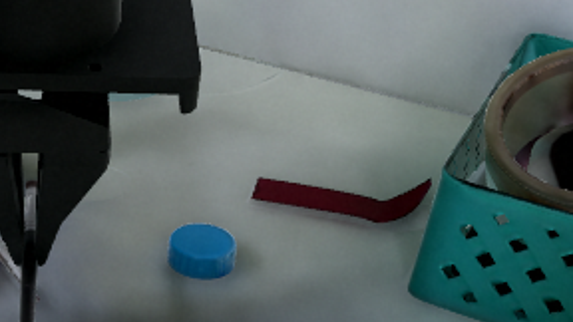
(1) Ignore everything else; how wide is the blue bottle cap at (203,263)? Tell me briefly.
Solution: About 3.0 cm across.
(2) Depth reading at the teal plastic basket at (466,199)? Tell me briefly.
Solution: About 46.0 cm.
